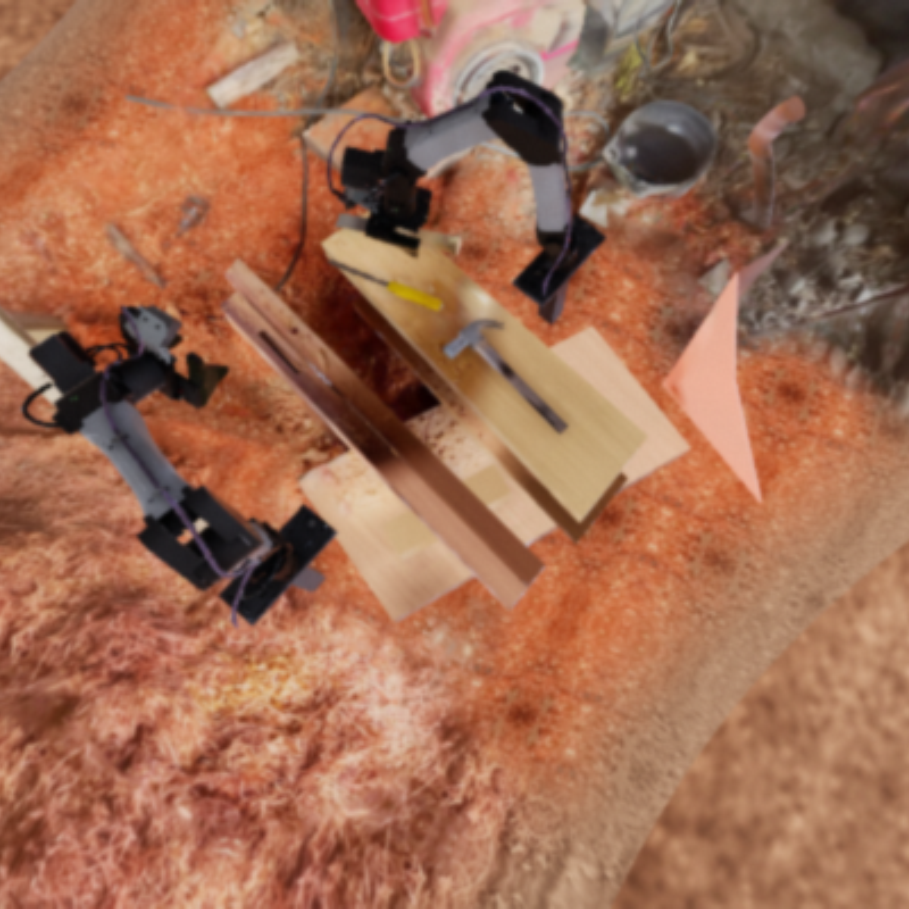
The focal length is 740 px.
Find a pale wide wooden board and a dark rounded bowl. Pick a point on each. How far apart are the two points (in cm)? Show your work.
Pale wide wooden board: pixel (576, 460), depth ≈ 141.7 cm
Dark rounded bowl: pixel (664, 126), depth ≈ 189.0 cm
Gap in the image plane ≈ 88.3 cm
Depth gap = 189.0 - 141.7 = 47.3 cm
Total distance = √(gap in the image plane² + depth gap²) = √(88.3² + 47.3²) = 100.2 cm
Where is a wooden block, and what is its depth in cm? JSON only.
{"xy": [417, 535], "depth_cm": 145.6}
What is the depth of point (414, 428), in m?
1.59
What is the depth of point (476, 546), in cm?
138.2
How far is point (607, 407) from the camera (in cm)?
145.3
